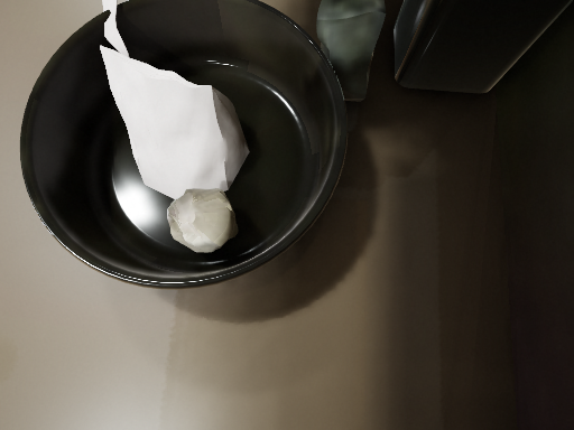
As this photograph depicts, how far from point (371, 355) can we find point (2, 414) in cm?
18.1

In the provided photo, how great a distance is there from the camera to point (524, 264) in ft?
0.606

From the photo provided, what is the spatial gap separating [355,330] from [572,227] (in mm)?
104

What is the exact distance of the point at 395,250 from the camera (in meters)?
0.201

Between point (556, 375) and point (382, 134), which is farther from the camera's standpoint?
point (382, 134)

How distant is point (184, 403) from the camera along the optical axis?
0.183 meters

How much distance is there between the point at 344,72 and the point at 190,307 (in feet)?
0.461

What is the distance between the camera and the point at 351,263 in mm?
199

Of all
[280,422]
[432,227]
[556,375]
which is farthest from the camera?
[432,227]

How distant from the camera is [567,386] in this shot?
15.2cm

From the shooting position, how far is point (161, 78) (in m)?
0.164

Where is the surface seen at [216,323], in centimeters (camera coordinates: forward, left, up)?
(19.2, 3.6, -5.5)

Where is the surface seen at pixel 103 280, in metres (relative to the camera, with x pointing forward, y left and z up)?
(0.198, 0.096, -0.034)

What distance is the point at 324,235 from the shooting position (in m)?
0.203

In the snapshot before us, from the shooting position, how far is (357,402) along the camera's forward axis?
7.21 inches

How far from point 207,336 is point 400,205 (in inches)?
4.83

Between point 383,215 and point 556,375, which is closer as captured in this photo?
point 556,375

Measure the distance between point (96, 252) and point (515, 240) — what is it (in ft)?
0.654

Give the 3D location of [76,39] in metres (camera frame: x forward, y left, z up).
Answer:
(0.177, 0.098, 0.082)

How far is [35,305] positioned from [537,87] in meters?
0.274

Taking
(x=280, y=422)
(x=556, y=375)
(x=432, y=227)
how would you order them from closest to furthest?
(x=556, y=375) < (x=280, y=422) < (x=432, y=227)

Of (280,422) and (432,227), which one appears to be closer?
(280,422)

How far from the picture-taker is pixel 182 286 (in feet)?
0.489
